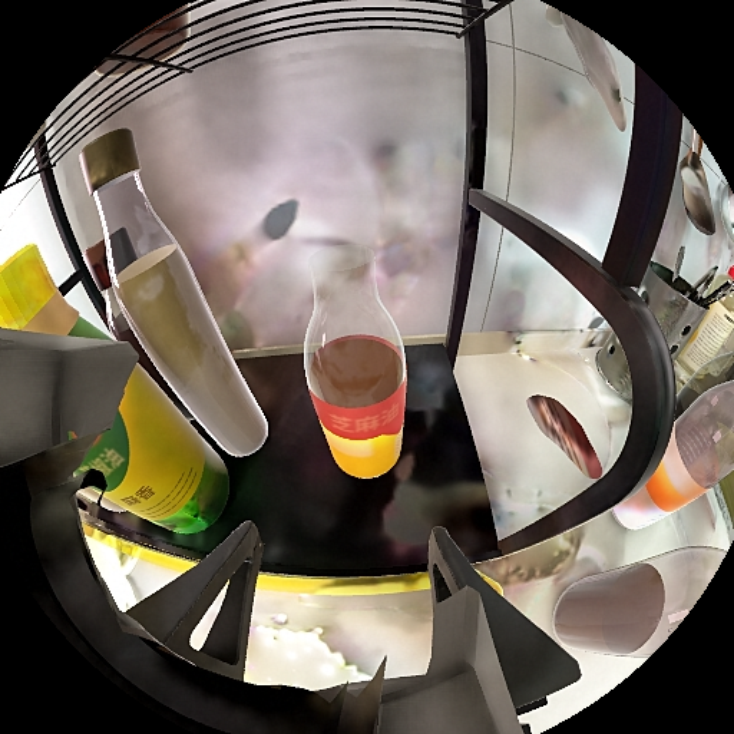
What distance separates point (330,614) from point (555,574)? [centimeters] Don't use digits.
eighteen centimetres
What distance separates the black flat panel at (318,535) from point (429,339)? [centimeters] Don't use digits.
twenty-three centimetres
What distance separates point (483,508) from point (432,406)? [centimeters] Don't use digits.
ten centimetres
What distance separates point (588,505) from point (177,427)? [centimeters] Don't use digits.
twenty-one centimetres
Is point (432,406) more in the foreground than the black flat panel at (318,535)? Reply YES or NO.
NO
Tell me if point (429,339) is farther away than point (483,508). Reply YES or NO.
YES
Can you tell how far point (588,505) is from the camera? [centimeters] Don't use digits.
seven centimetres
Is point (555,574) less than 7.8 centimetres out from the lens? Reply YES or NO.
NO
